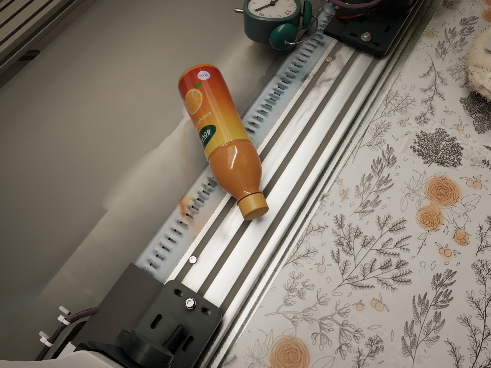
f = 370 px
gripper aperture needed for the orange juice bottle at pixel (x=196, y=86)? Round it.
6 centimetres
distance camera the white plush toy
Round it.
45 centimetres
